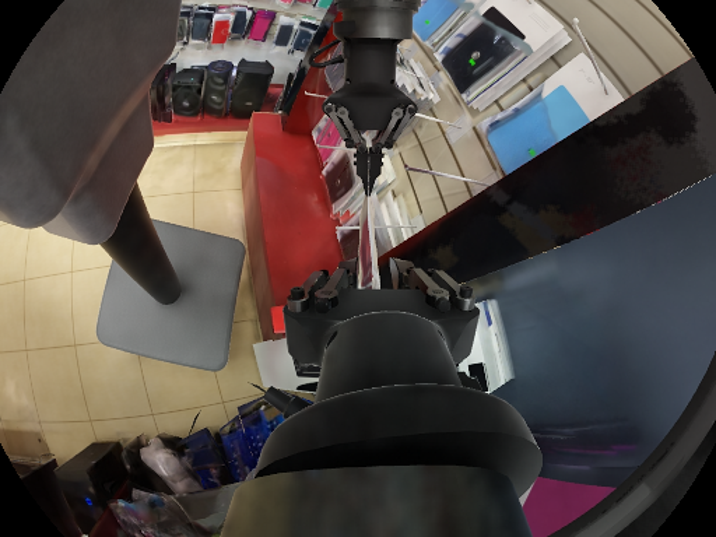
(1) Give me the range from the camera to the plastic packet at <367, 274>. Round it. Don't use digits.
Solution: twenty-six centimetres
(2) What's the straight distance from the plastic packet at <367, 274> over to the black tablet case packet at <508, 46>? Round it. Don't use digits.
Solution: sixty-one centimetres
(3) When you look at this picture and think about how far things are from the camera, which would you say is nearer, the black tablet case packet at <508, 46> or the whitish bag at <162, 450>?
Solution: the black tablet case packet
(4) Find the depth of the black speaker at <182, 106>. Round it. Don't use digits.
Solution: one hundred seventeen centimetres
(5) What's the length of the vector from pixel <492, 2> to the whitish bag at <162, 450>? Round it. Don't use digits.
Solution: one hundred seventy-seven centimetres
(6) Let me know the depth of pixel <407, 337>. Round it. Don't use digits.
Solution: eight centimetres
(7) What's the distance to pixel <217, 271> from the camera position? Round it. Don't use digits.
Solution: one hundred two centimetres
